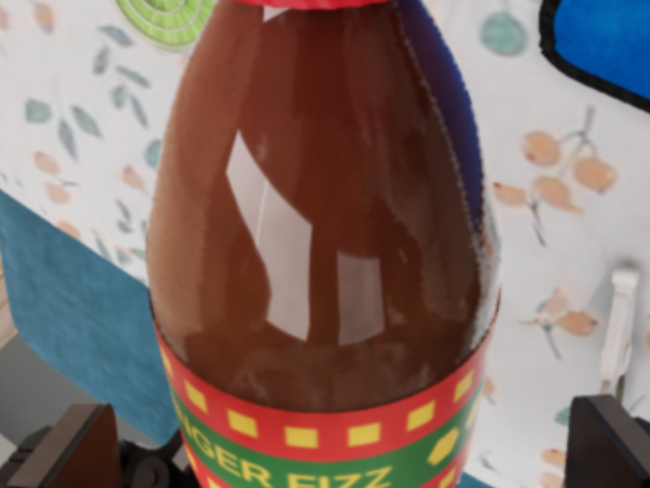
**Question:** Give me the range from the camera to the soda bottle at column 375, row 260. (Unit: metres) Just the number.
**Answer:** 0.108

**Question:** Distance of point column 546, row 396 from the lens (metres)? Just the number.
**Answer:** 0.471

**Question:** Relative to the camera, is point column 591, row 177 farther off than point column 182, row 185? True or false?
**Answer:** True.

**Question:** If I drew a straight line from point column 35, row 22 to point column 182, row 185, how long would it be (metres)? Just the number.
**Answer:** 0.463

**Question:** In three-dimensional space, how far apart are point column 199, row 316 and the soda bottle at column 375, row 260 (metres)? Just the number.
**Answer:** 0.029

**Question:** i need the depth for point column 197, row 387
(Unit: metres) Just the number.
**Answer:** 0.128

